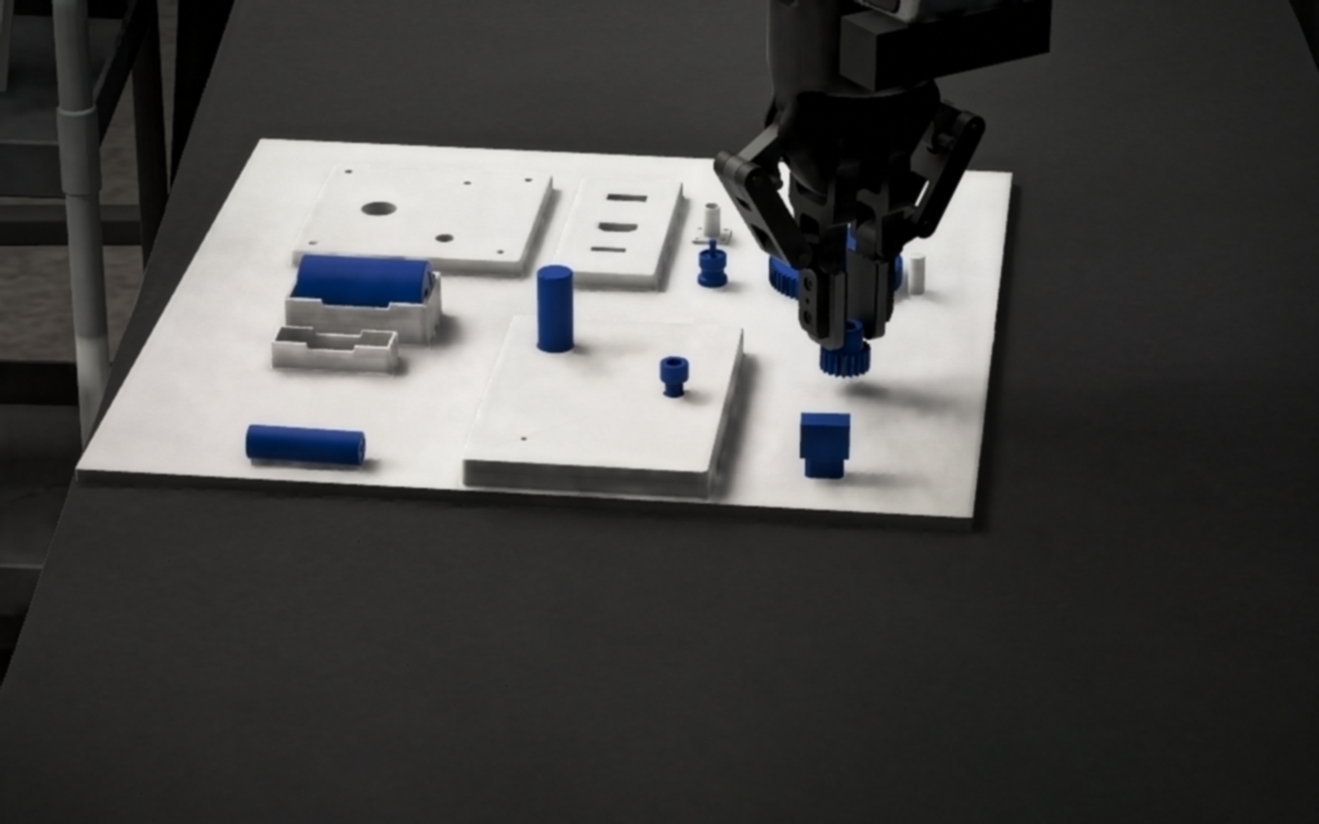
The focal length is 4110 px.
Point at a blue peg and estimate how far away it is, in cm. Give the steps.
Location: (553, 310)
Edges: (555, 265), (555, 352)
Apparent size = 352 - 265 = 87 px
Actual size: about 3.9 cm
Distance from the camera = focal length * actual size / apparent size = 4110 * 3.9 / 87 = 184.2 cm
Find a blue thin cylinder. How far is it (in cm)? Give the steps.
Location: (313, 446)
Edges: (246, 441), (365, 449)
Apparent size = sqrt((365 - 246)^2 + (449 - 441)^2) = 119 px
Actual size: about 5.1 cm
Distance from the camera = focal length * actual size / apparent size = 4110 * 5.1 / 119 = 176.1 cm
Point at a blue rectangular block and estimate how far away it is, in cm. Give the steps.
Location: (823, 446)
Edges: (825, 413), (825, 478)
Apparent size = 478 - 413 = 65 px
Actual size: about 2.8 cm
Distance from the camera = focal length * actual size / apparent size = 4110 * 2.8 / 65 = 177.0 cm
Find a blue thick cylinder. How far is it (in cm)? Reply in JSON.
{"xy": [371, 289], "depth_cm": 186.8}
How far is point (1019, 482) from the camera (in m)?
1.761
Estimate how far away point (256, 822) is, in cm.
150.9
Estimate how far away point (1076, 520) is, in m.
1.728
